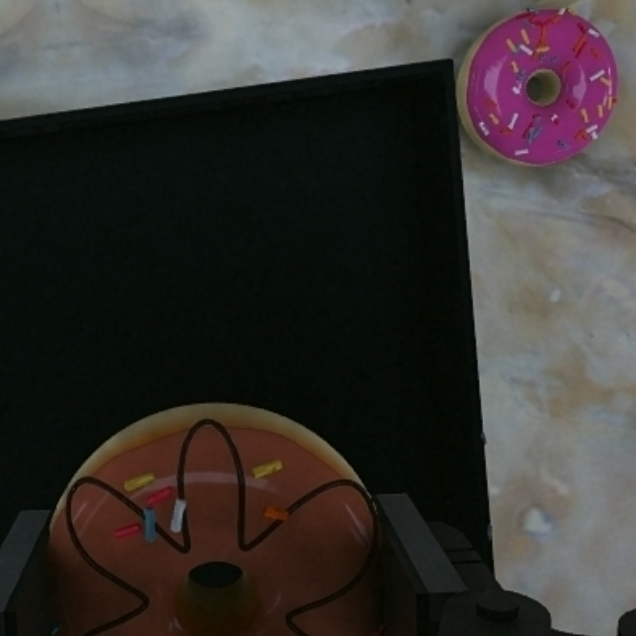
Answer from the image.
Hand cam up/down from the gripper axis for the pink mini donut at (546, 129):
Up.
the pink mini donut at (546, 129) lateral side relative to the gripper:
Right.
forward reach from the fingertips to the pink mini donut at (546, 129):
18.7 centimeters.
